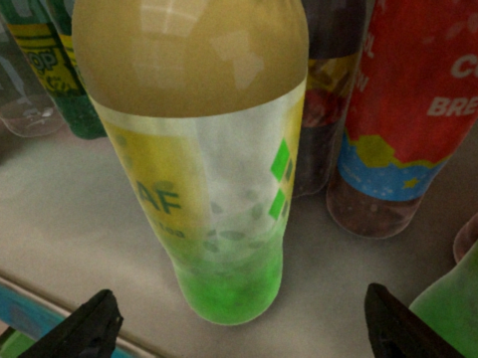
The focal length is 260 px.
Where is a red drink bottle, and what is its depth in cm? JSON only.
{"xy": [460, 59], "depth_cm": 10.4}
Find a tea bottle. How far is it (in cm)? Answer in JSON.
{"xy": [149, 72], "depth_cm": 5.1}
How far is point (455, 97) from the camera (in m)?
0.12
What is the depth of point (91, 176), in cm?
26.2
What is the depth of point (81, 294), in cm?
17.3
